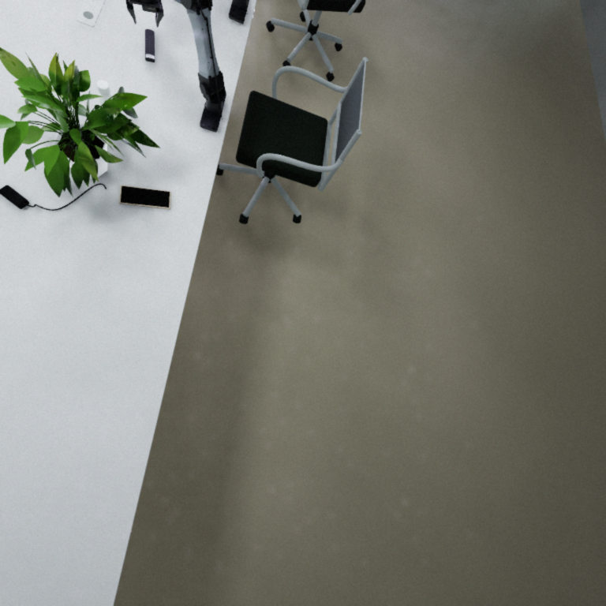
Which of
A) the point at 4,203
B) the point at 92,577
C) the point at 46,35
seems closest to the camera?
the point at 92,577

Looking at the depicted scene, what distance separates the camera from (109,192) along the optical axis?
114.9 centimetres

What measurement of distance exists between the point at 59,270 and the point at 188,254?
39.0 cm

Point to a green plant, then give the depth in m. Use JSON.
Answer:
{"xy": [84, 158], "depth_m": 0.927}

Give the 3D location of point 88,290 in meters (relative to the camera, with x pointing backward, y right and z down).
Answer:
(-1.054, -0.679, -0.039)

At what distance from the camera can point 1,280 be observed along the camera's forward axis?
984 mm

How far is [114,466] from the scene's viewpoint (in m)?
0.965

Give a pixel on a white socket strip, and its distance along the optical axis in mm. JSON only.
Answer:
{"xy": [91, 6], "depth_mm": 1295}

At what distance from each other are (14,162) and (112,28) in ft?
2.256

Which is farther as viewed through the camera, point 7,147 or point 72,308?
point 72,308

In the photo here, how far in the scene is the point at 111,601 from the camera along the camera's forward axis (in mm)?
891

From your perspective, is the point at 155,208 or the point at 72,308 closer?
the point at 72,308

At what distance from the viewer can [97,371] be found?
100.8 centimetres

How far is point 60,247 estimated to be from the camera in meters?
1.057

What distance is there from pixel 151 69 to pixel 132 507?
1.558 m

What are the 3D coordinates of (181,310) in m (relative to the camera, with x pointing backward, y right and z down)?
(-1.131, -0.415, 0.025)

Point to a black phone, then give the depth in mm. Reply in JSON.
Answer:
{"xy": [144, 197], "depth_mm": 1176}

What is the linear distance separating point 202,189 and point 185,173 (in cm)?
8.6

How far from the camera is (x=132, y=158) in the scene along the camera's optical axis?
3.949ft

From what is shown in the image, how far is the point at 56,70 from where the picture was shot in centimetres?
90.4
